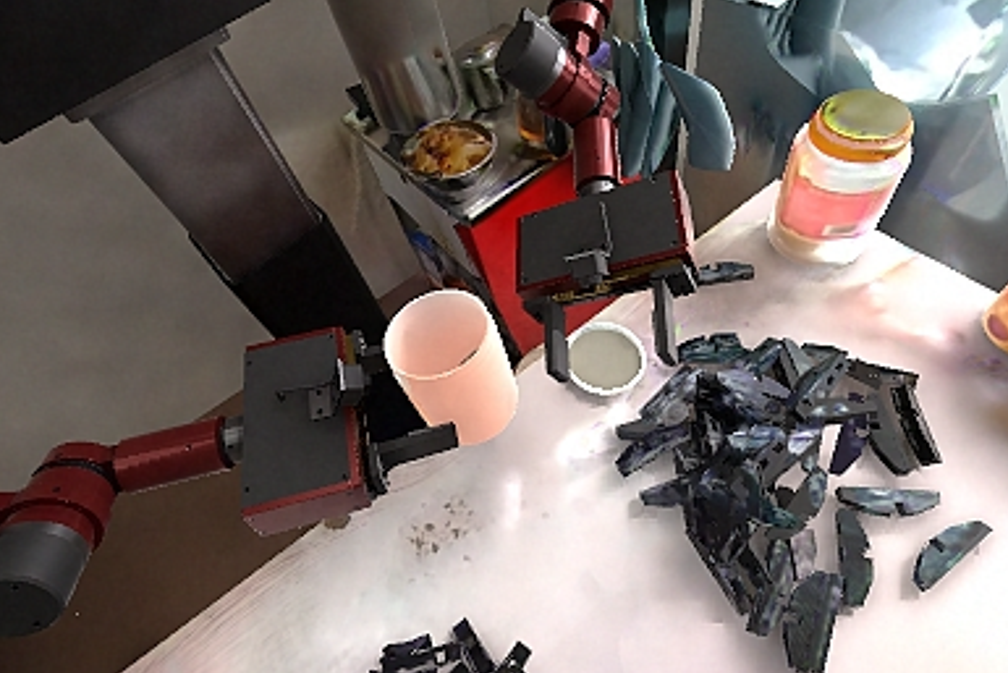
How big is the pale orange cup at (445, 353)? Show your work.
Real span ~ 13.4 cm
Edge pixels: (418, 298), (489, 439)
Span in pixels = sqrt((489 - 418)**2 + (439 - 298)**2) = 158 px
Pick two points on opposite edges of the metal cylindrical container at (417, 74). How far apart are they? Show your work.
Real span ~ 15.4 cm
Edge pixels: (343, 44), (437, 2)
Span in pixels = sqrt((437 - 343)**2 + (44 - 2)**2) = 103 px
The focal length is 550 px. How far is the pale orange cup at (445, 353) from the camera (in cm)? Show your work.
Distance = focal length * real span / span in pixels = 550 * 13.4 / 158 = 46.6 cm
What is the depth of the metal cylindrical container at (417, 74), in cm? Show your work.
Distance = focal length * real span / span in pixels = 550 * 15.4 / 103 = 82.2 cm
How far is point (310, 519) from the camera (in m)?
0.41
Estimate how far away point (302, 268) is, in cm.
78.7
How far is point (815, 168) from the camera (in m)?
0.54
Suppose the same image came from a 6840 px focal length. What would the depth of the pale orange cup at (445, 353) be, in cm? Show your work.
Distance = focal length * real span / span in pixels = 6840 * 13.4 / 158 = 580.1 cm
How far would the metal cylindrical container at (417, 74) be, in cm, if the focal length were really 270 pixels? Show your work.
Distance = focal length * real span / span in pixels = 270 * 15.4 / 103 = 40.4 cm
